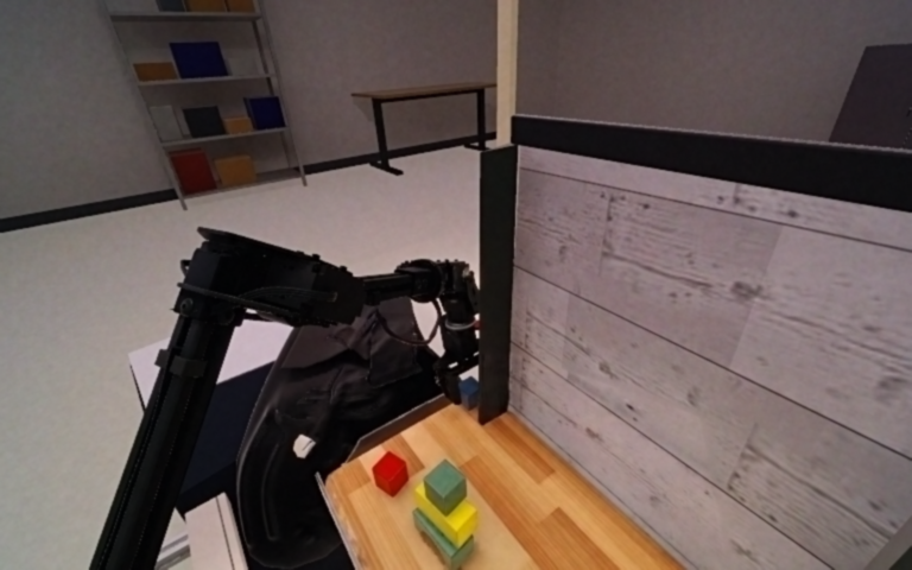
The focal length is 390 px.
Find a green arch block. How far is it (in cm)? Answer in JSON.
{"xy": [443, 543], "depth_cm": 37.2}
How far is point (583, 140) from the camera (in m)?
0.303
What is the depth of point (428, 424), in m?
0.530
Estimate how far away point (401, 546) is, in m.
0.398
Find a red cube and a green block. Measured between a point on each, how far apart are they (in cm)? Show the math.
Red cube: pixel (387, 467), depth ≈ 44.3 cm
Green block: pixel (449, 485), depth ≈ 36.0 cm
Offset across the image ≈ 7.4 cm
Depth offset = 44.3 - 36.0 = 8.3 cm
Straight-line distance = √(offset across the image² + depth offset²) = √(7.4² + 8.3²) = 11.1 cm
